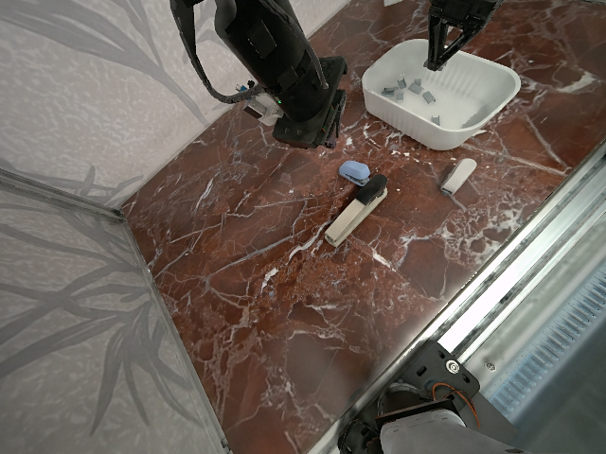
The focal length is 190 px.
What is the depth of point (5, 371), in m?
0.241
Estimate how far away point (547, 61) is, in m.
0.387
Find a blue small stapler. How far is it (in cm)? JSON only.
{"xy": [352, 167], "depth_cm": 37.2}
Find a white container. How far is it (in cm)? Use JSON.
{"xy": [478, 90], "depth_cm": 37.6}
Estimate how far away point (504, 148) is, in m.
0.354
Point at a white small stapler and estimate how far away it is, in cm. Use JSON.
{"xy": [454, 183], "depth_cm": 32.9}
